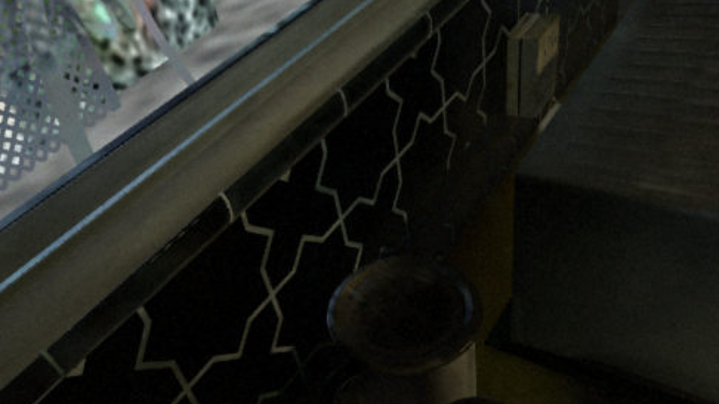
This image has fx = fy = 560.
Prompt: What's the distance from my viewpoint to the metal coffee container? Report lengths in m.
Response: It's roughly 0.472 m from the lens.

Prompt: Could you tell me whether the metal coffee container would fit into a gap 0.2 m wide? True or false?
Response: true

